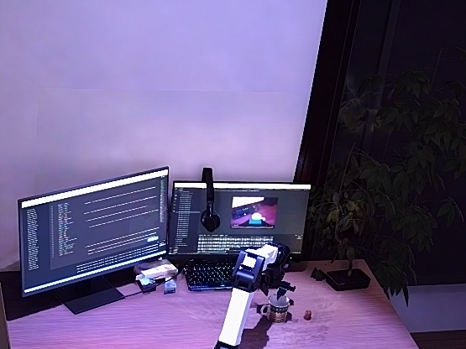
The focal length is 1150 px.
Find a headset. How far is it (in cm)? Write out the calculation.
Position in the image: (212, 222)
Endpoints: (210, 167), (210, 232)
Size in pixels = 232 − 167 = 65 px
Actual size ≈ 24.2 cm
Distance = focal length × actual size ÷ size in pixels = 1150 × 24.2 ÷ 65 = 428.2 cm
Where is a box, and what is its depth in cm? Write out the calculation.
Position in the image: (159, 269)
Endpoints: (136, 273), (174, 266)
Size in pixels = √((174 − 136)² + (273 − 266)²) = 39 px
Actual size ≈ 14.9 cm
Distance = focal length × actual size ÷ size in pixels = 1150 × 14.9 ÷ 39 = 439.4 cm
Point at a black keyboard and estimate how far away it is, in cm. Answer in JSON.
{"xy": [196, 276], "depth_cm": 445.0}
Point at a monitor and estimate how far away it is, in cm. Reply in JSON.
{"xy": [101, 243], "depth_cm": 414.2}
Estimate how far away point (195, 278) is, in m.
4.44
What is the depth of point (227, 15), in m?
4.06
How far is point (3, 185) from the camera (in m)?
4.15
